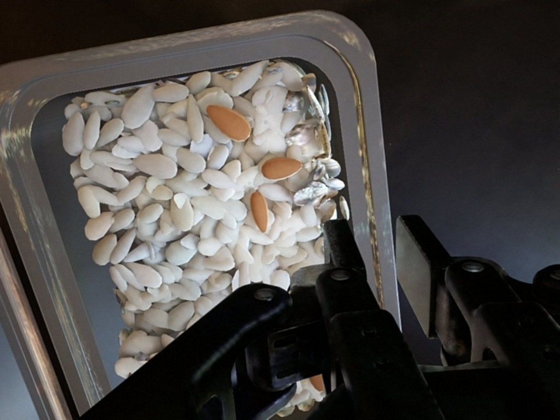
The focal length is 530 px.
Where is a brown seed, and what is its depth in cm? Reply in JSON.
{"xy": [258, 210], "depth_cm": 20.7}
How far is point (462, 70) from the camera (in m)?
0.244
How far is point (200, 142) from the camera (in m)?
0.202
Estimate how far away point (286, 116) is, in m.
0.198
